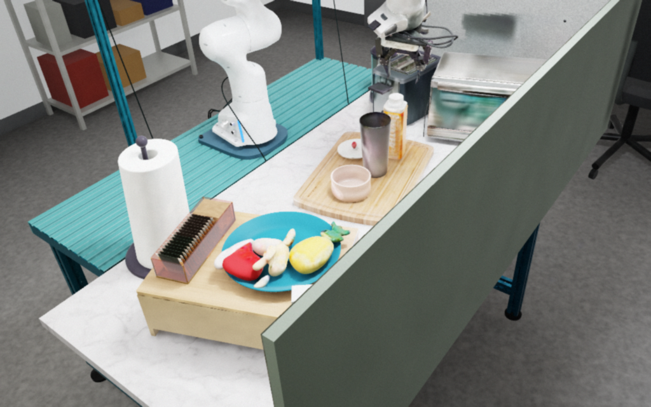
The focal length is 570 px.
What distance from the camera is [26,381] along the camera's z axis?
7.302 feet

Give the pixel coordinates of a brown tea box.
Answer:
(188, 273)

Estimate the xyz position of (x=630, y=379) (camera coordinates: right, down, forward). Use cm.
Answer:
(110.8, 63.9, 208.9)

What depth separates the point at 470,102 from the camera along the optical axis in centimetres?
171.3

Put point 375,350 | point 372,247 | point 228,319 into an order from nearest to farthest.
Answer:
1. point 372,247
2. point 375,350
3. point 228,319

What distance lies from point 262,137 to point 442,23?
2.576 ft

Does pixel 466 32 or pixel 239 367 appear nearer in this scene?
pixel 239 367

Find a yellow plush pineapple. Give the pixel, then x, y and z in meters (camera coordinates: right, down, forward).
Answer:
[310,259], at (-0.030, 0.112, 1.160)

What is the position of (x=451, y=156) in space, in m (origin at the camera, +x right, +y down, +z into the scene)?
(0.201, -0.076, 0.921)

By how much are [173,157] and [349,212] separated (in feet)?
1.605

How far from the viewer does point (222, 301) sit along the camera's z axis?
114.0 cm

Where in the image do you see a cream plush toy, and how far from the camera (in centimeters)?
(273,252), 117.4 centimeters

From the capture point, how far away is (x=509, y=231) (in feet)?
4.395

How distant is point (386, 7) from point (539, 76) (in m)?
0.397

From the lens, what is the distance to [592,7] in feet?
5.579

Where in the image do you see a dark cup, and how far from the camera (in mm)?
[370,145], 1583 mm

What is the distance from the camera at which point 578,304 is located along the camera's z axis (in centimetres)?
238.7

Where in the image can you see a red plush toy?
(240, 259)

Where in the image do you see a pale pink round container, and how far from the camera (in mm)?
(346, 187), 1531 mm

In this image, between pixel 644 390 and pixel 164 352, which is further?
pixel 644 390

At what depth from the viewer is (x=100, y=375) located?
7.232 feet

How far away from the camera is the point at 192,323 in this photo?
3.895 ft

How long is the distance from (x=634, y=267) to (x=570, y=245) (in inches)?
10.80
